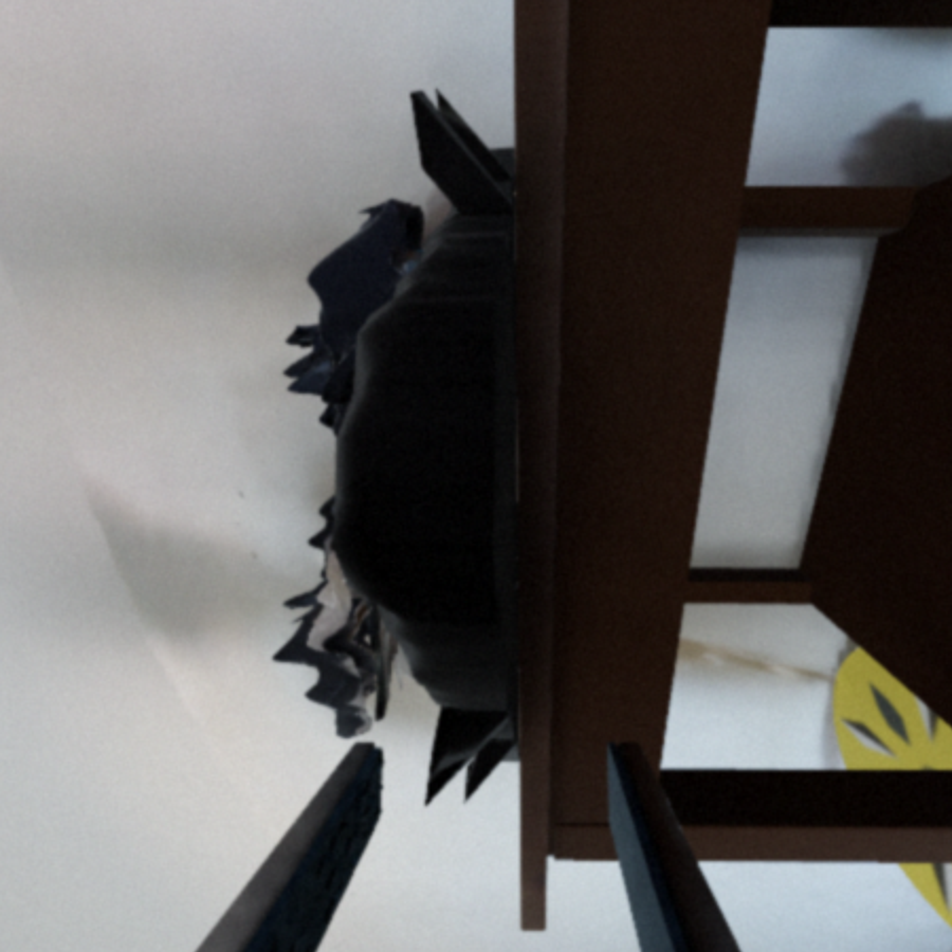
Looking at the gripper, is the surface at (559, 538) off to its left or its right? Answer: right
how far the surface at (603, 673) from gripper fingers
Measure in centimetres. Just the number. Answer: 14.0
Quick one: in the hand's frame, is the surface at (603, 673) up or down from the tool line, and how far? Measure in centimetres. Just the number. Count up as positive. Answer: -2.9
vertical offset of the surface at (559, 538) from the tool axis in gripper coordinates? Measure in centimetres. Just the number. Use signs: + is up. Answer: 5.6
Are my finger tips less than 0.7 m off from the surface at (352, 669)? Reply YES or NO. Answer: YES.
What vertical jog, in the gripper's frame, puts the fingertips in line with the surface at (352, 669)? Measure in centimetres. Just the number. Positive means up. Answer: -10.8
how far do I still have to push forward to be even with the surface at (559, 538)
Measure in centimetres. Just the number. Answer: 9.3
